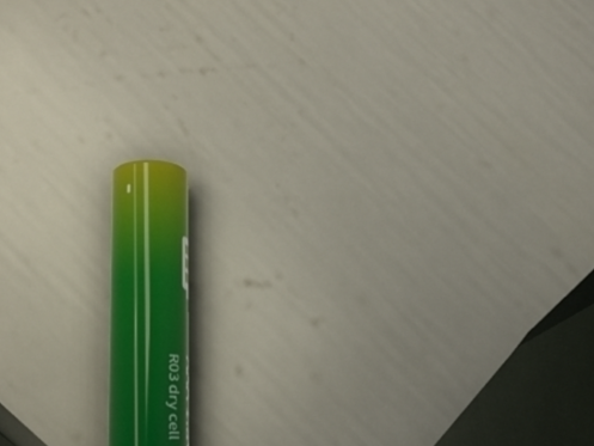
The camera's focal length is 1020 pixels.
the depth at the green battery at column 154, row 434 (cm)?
Roughly 12.6 centimeters.
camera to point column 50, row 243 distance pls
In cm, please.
Roughly 14.1 centimeters.
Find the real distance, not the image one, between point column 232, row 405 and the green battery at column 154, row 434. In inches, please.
Roughly 0.6 inches.
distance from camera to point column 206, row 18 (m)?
Roughly 0.151 meters.
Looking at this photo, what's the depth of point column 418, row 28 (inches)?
Roughly 6.0 inches.
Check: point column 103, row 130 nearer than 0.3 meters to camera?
Yep.
